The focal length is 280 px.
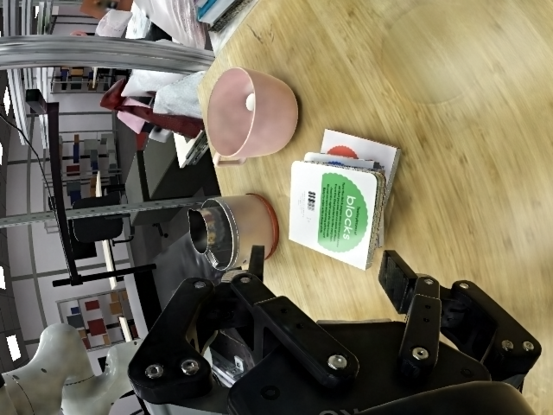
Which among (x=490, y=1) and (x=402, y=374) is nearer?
(x=402, y=374)

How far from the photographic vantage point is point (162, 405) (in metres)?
0.06

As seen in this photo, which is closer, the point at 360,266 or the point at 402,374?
the point at 402,374

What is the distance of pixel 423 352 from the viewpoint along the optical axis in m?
0.07

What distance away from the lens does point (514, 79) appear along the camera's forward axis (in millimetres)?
170

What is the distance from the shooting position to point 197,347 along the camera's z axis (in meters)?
0.09

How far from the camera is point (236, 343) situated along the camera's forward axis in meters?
0.61

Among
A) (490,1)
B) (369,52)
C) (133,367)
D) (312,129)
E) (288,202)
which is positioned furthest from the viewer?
(288,202)

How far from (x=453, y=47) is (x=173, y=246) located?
0.92 metres

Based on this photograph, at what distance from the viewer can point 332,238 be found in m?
0.27

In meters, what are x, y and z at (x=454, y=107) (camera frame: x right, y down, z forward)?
(0.172, -0.097, 0.223)

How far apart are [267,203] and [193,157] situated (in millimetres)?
839

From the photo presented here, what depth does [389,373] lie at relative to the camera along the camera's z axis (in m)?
0.07

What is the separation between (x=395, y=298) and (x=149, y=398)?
124 millimetres

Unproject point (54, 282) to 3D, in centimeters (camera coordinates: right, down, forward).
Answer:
(-82.7, 27.8, 78.9)

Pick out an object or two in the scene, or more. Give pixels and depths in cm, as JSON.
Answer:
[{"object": "pink container", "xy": [273, 108], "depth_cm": 33.0}]

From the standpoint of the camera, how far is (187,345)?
0.07 metres

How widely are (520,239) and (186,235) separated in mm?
789
